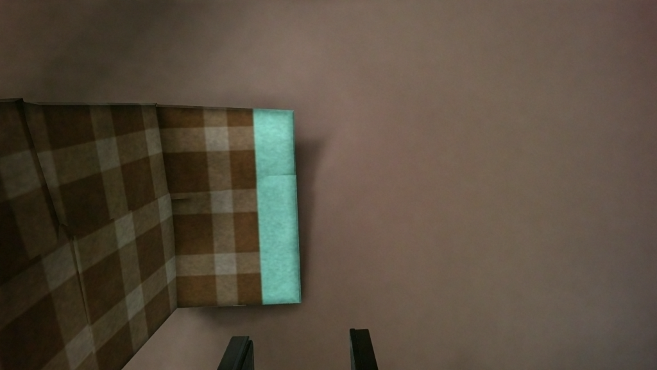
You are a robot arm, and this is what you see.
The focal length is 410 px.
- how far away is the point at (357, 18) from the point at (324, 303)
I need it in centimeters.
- 20 centimeters
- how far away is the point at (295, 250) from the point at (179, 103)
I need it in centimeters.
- 14 centimeters
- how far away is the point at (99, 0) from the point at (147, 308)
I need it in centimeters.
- 25 centimeters
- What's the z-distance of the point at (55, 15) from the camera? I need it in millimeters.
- 323 millimeters
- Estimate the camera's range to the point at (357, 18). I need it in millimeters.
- 290 millimeters
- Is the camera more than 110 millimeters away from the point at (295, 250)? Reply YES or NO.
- YES
